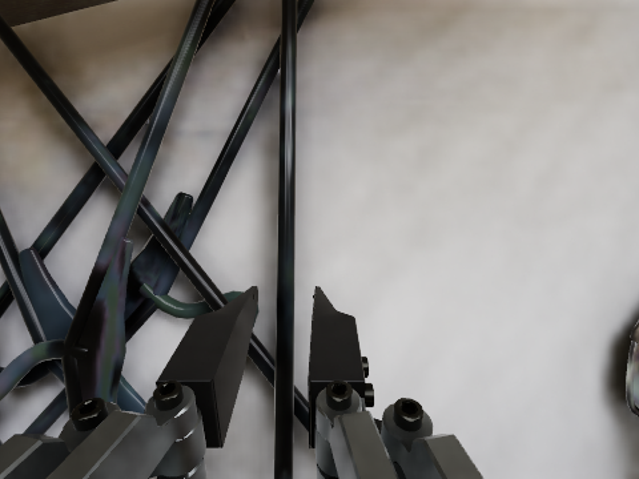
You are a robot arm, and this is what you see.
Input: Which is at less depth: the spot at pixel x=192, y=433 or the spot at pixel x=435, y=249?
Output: the spot at pixel x=192, y=433
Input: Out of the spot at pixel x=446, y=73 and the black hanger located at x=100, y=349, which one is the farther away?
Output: the spot at pixel x=446, y=73
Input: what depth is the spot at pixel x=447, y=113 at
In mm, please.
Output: 159 mm
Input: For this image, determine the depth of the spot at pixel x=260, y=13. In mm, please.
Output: 172 mm
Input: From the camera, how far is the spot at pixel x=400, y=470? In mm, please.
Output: 60 mm
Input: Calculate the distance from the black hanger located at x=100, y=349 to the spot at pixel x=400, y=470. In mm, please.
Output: 120 mm
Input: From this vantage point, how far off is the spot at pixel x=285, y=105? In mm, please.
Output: 141 mm
